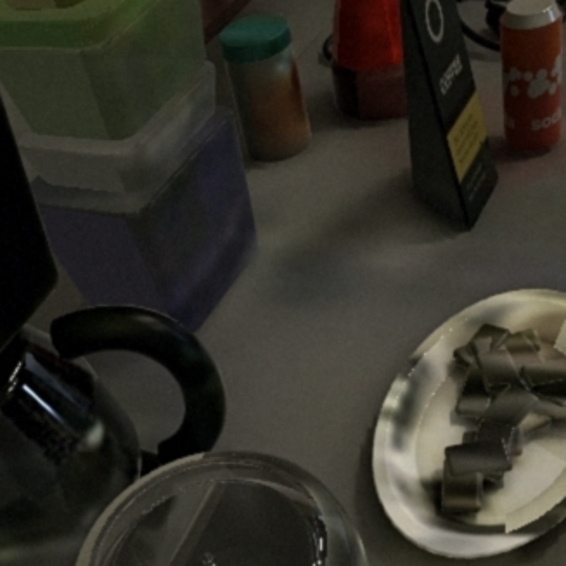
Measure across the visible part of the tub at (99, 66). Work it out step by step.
True size ≈ 13.9 cm
Opposite edges: (19, 110), (203, 39)
Size in the image = sqrt((203 - 19)^2 + (110 - 39)^2) = 197 px
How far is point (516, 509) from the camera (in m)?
0.518
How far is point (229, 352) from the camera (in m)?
0.687
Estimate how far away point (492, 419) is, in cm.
55.0
